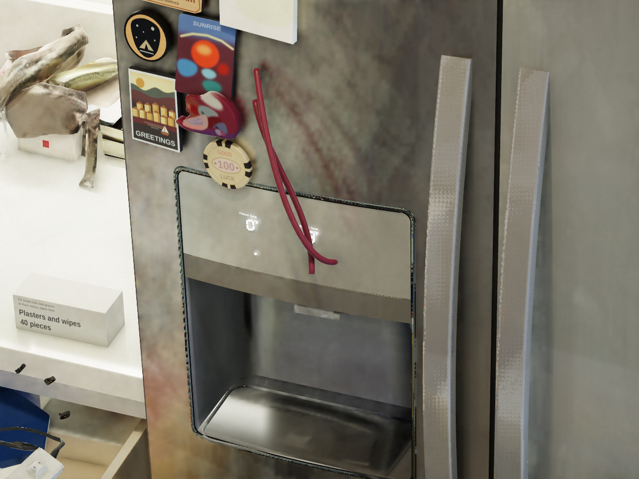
Prompt: Please report the distance between the lens and the sunrise fridge magnet seen at x=200, y=54.
1) 2.5 meters
2) 1.3 meters
Response: 1

Prompt: The taupe bag seen at x=40, y=110 further away than the dark red cord seen at x=258, y=113?
1) Yes
2) No
Response: 1

Prompt: What's the distance from my viewpoint to the token fridge magnet seen at x=227, y=165?
1) 1.4 meters
2) 2.6 meters
Response: 2

Prompt: Tell me the distance from the camera to the round fridge magnet seen at x=155, y=40.
1) 4.9 meters
2) 0.7 meters
3) 1.3 meters
4) 2.5 meters
Response: 4

